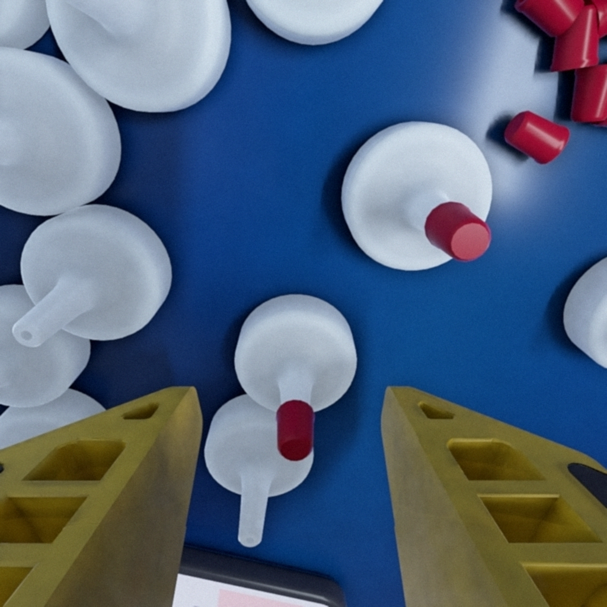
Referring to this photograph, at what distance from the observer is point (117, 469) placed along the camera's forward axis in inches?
2.38

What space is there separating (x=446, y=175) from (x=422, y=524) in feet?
0.217

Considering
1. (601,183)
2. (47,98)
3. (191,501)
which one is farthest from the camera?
(191,501)

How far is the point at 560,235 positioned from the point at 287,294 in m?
0.072

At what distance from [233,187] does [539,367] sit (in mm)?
101

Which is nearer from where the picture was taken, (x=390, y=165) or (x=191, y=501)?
(x=390, y=165)

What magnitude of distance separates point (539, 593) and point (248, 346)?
7.5 cm

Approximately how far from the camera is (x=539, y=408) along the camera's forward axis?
129 mm

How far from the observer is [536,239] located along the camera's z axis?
0.106m

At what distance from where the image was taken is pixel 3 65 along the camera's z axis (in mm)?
78

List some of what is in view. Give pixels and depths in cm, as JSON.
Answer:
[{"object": "white nozzle", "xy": [303, 329], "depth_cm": 10.2}, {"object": "red plug", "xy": [568, 46], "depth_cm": 8.3}]

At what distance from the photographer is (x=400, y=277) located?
110 millimetres

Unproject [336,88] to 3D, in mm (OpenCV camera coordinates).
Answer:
(7, -47, 91)

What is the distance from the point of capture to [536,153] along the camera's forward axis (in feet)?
0.296

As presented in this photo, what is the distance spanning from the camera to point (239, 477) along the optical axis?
12.2 cm

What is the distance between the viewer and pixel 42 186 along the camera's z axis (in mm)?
87

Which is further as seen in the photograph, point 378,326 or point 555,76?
point 378,326

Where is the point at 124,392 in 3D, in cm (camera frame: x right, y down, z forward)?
(-5.4, 2.7, 12.5)
